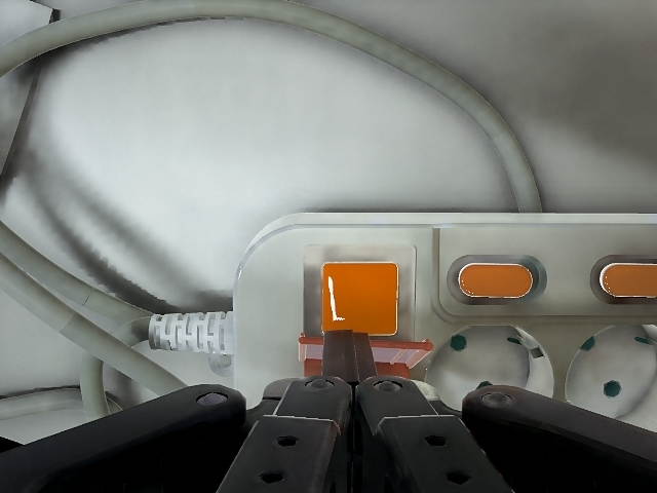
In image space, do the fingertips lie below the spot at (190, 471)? No.
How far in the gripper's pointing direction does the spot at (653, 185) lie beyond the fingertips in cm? 7.0 cm.
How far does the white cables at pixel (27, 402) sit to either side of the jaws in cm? 11.3 cm to the left.
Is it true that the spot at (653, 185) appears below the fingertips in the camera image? No.
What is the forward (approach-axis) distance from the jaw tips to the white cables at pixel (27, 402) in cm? 6.1 cm.
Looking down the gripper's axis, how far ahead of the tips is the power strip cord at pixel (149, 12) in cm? 6.3 cm.
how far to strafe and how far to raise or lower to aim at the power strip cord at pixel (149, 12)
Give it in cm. 6.3 cm to the left, then 10.0 cm up.
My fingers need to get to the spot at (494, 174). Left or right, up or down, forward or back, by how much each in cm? 5.4 cm to the right, then 4.7 cm up, then 7.0 cm forward.
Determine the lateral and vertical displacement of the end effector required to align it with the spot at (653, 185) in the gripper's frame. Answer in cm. 11.1 cm to the right, then 4.3 cm up.
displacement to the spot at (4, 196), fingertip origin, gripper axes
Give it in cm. 12.0 cm to the left, then 3.9 cm up, then 7.1 cm forward.
